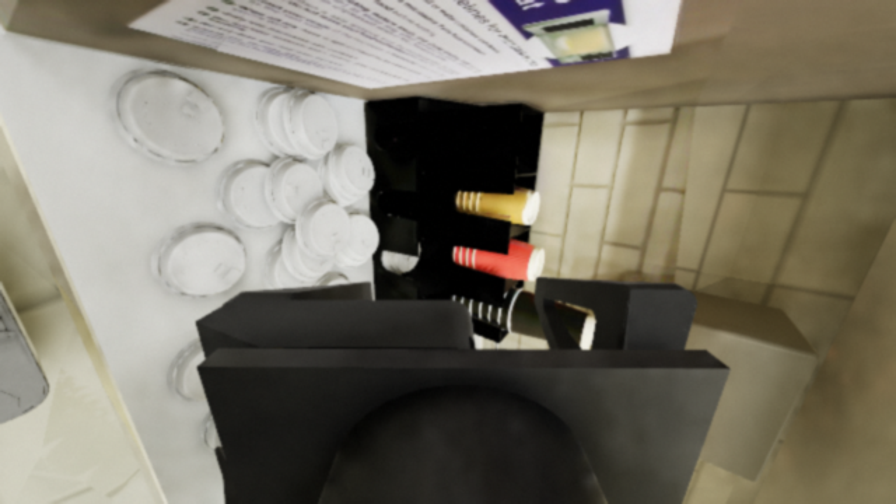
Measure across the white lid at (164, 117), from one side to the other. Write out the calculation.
Actual size ≈ 8.0 cm
Opposite edges: (141, 153), (190, 81)
Size in the image = √((190 - 141)² + (153 - 81)²) = 87 px
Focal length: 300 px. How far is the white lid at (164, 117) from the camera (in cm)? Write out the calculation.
Distance from the camera = focal length · actual size / size in the image = 300 · 8.0 / 87 = 27.6 cm
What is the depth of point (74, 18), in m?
0.178
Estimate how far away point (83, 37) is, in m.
0.209
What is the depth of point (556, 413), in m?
0.061
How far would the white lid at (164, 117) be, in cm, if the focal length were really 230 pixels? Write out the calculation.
Distance from the camera = focal length · actual size / size in the image = 230 · 8.0 / 87 = 21.1 cm
